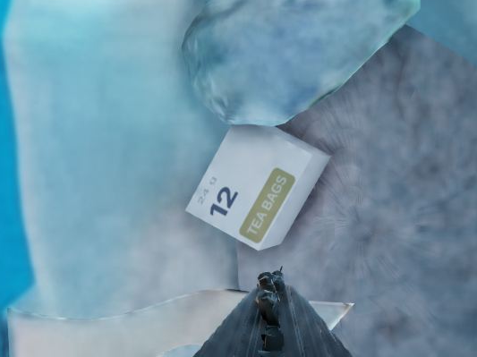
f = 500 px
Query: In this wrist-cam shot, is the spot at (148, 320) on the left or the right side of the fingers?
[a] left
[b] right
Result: [a] left
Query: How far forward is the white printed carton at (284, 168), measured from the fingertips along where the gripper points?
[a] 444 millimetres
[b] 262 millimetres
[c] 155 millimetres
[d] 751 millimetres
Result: [c] 155 millimetres
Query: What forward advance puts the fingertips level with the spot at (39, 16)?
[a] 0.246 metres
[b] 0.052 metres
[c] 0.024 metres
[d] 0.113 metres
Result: [d] 0.113 metres
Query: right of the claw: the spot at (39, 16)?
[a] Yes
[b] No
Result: [b] No
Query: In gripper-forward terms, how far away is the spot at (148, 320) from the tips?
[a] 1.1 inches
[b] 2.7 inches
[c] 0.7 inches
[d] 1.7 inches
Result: [b] 2.7 inches
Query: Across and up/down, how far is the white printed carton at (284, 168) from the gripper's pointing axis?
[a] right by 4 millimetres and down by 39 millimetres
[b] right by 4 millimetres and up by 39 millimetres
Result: [a] right by 4 millimetres and down by 39 millimetres
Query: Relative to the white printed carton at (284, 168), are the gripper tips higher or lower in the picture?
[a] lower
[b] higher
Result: [a] lower
